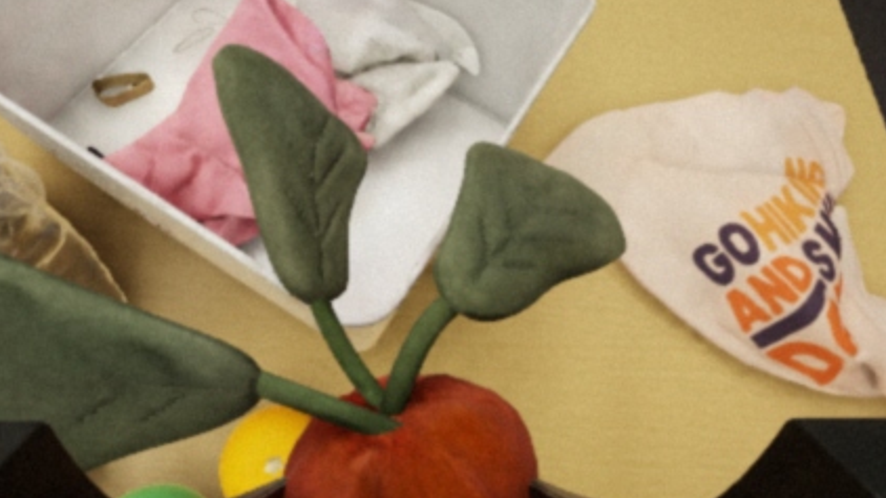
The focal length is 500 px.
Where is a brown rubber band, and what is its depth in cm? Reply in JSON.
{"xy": [118, 78], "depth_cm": 45.7}
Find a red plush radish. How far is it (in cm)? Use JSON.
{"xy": [28, 343], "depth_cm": 11.4}
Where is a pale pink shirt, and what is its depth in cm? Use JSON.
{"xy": [725, 177], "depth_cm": 41.9}
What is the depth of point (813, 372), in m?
0.394
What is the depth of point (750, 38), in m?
0.541
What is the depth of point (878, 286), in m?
0.452
